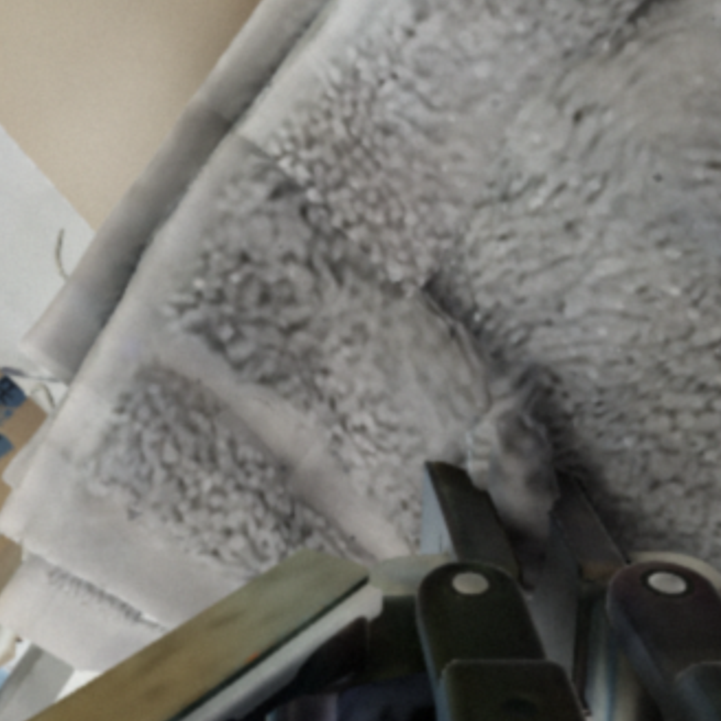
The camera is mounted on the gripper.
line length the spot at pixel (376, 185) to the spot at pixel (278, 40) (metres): 0.031
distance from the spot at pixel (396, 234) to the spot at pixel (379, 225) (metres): 0.003
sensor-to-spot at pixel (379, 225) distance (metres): 0.162
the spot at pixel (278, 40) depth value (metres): 0.172
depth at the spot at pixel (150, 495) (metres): 0.163
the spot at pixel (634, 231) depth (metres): 0.150
